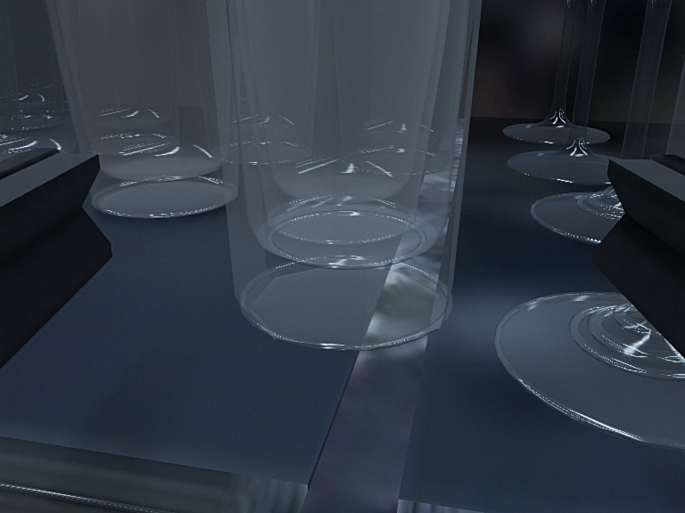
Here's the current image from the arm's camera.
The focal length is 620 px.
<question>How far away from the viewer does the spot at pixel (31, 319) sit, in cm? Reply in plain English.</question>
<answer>It's about 8.9cm away.</answer>
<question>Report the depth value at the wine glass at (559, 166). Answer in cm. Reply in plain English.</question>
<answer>30.9cm or so.</answer>
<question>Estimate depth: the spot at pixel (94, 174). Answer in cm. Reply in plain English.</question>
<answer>I'd say 11.1cm.</answer>
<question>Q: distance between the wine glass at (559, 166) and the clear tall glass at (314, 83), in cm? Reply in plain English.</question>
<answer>Around 21.7cm.</answer>
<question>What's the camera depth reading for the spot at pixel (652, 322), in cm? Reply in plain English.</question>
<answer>The spot at pixel (652, 322) sits about 9.4cm away.</answer>
